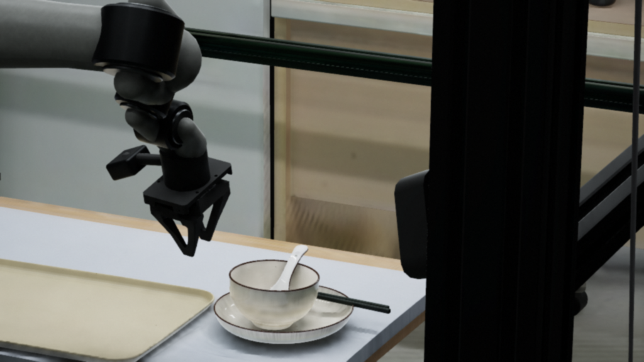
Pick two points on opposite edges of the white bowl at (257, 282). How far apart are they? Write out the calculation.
Real size ≈ 11.1 cm
Edges: (230, 294), (317, 294)
Size in pixels = 317 - 230 = 87 px
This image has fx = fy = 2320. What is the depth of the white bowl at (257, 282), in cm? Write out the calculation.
Distance = focal length · real size / size in pixels = 2320 · 11.1 / 87 = 296.0 cm
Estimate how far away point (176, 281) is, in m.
3.160
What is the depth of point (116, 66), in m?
2.368
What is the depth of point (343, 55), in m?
3.965
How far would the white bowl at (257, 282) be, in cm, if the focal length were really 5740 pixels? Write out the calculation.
Distance = focal length · real size / size in pixels = 5740 · 11.1 / 87 = 732.3 cm
